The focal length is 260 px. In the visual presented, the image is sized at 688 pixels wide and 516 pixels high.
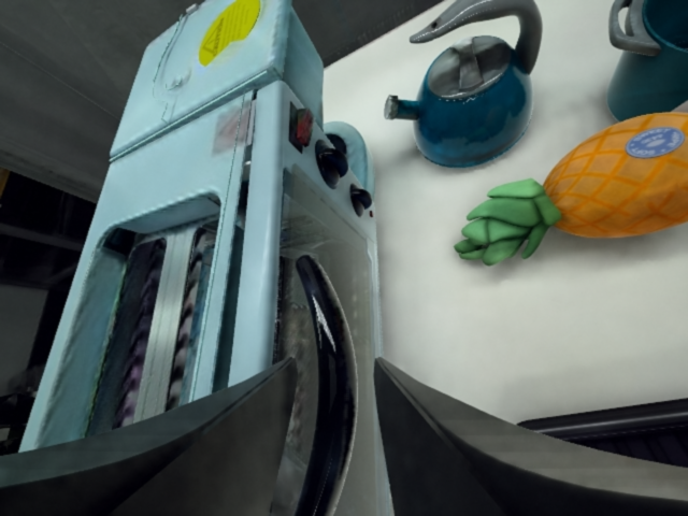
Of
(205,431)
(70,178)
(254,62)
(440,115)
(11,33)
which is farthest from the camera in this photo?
(70,178)

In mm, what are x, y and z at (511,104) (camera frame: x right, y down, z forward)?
(157, -144, 247)

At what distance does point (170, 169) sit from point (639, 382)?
37.2cm

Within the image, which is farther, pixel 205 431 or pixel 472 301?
pixel 472 301

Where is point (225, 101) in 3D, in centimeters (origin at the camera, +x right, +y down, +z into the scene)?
(-7.9, -10.4, 17.6)

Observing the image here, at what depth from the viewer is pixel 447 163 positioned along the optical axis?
0.303 meters

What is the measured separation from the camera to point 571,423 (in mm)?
186

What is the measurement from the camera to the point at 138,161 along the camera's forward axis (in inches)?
8.03

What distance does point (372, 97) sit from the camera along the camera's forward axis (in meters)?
0.396

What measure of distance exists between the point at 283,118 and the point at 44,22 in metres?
1.037

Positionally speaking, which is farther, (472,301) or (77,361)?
(472,301)

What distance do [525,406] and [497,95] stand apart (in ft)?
0.902

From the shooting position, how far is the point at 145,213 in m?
0.177

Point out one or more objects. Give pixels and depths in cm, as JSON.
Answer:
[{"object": "orange plush toy", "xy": [625, 180], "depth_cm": 17.3}, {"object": "kettle", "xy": [473, 129], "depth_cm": 25.9}, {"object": "kitchenware", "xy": [449, 80], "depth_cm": 25.3}]

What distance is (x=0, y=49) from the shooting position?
2.404ft

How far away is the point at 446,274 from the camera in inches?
10.96

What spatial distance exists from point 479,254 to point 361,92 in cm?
31.5

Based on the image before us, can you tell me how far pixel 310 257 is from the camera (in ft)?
0.442
